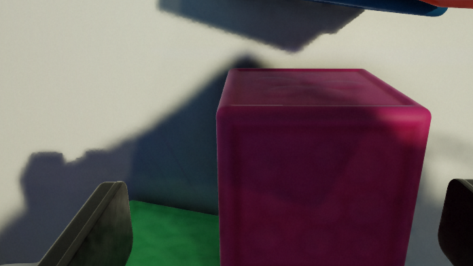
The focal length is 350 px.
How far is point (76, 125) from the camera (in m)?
0.146
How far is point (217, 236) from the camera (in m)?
0.144
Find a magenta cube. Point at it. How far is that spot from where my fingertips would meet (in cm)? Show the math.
Where the fingertips would meet: at (281, 187), depth ~ 10.7 cm
Magenta cube: at (319, 207), depth ~ 9.4 cm
Ahead = object depth - fingertip depth = 9.4 - 10.7 = -1.3 cm
Right of the fingertips ~ 0.9 cm
Down from the fingertips ~ 0.3 cm
Distance = sqrt(ahead**2 + right**2 + down**2) = sqrt((-1.3)**2 + 0.9**2 + 0.3**2) = 1.6 cm
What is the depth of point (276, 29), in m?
0.132
